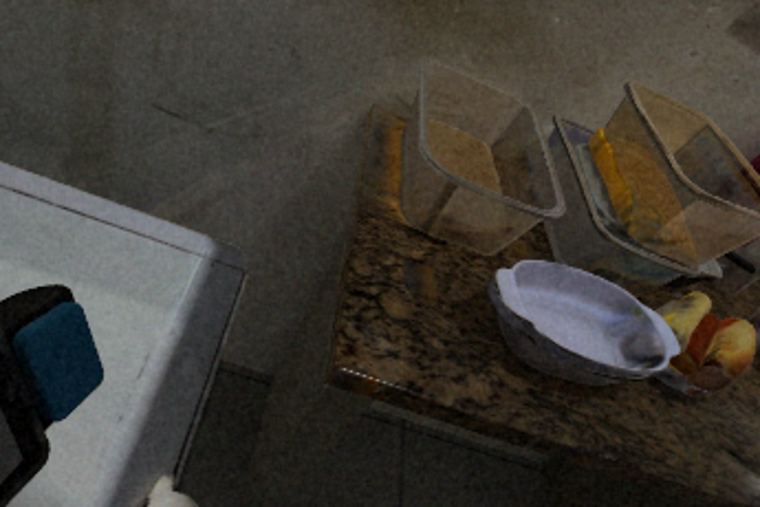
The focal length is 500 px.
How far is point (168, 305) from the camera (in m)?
0.457
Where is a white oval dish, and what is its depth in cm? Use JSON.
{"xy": [547, 358], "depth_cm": 53.2}
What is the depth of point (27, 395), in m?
0.099
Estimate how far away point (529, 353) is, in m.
0.545
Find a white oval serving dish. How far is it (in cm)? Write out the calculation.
Position in the image: (611, 320)
Edges: (493, 274), (669, 361)
Size in the image = √((669 − 493)² + (361 − 274)²) = 196 px
True size ≈ 22.3 cm
Depth = focal length × true size / size in the image = 500 × 22.3 / 196 = 56.9 cm
